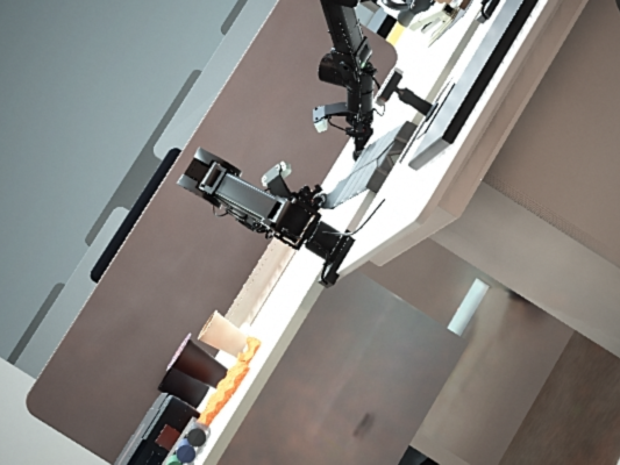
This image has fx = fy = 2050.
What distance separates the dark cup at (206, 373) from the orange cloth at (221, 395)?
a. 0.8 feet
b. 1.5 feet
a
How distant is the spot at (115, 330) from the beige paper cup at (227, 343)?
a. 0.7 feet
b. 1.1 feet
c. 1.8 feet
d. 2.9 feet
b
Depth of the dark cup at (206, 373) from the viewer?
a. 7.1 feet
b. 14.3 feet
b
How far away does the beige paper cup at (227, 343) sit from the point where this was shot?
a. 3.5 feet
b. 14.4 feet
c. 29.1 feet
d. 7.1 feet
b
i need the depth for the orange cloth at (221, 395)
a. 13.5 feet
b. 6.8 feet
a
